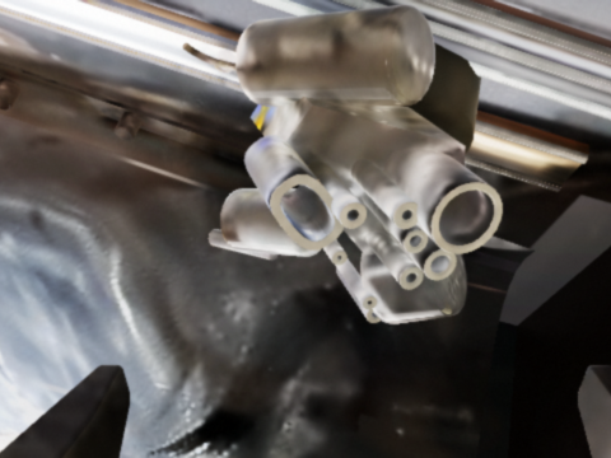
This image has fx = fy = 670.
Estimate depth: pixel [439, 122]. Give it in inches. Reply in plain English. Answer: From the lens, pixel [439, 122] is about 6.5 in away.
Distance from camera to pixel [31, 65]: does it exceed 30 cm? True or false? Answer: false
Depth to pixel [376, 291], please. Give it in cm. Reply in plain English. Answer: From the lens, pixel [376, 291] is about 17.6 cm away.
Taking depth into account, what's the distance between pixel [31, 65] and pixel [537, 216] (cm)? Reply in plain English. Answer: Straight-line distance, pixel [31, 65] to pixel [537, 216]: 18.6 cm.
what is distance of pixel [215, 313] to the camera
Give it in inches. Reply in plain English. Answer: Measured from the camera, pixel [215, 313] is 9.8 in away.
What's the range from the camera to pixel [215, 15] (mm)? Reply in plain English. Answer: The distance from the camera to pixel [215, 15] is 194 mm.
